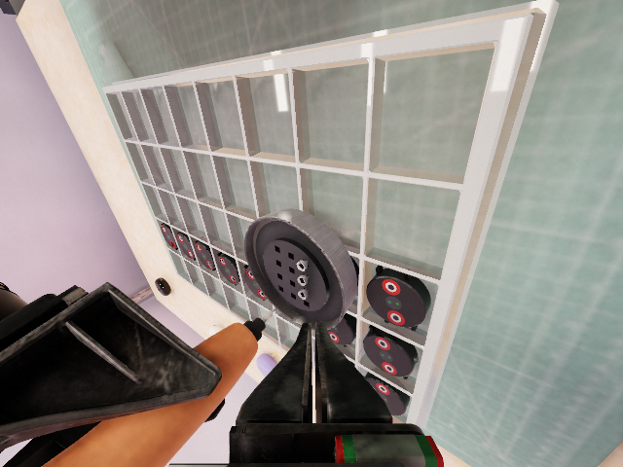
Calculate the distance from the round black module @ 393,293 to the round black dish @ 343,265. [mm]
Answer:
42mm
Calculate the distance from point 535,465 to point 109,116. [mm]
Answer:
640mm
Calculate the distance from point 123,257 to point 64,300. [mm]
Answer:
784mm
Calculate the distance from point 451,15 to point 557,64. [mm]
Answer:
49mm
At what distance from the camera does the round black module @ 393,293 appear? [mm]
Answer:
184mm
